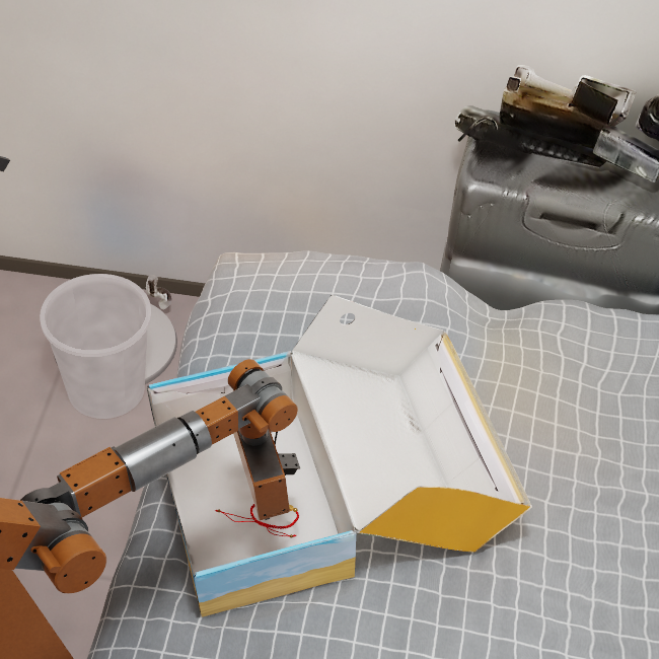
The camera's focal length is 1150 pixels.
lens-to-white bin at (101,314) distance (cm): 254
camera-to-pixel (274,373) distance (cm): 183
distance from camera to pixel (238,540) (cm): 172
distance from camera to pixel (309,391) (cm): 176
pixel (448,372) z-depth (cm): 185
